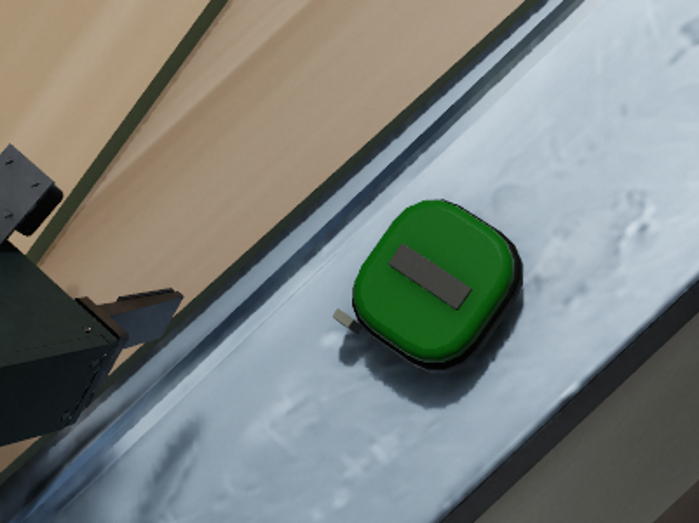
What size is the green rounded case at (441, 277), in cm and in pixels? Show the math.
Actual size ≈ 7.2 cm
Edge pixels: (393, 350), (480, 219)
Apparent size = √((480 − 393)² + (350 − 219)²) = 157 px
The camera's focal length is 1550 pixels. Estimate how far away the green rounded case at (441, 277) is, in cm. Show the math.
Depth = focal length × actual size / apparent size = 1550 × 7.2 / 157 = 71.1 cm
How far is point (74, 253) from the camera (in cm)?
78.7
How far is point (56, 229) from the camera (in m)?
0.788
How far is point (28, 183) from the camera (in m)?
0.619
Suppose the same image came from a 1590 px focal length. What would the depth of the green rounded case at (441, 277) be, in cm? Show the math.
Depth = focal length × actual size / apparent size = 1590 × 7.2 / 157 = 72.9 cm
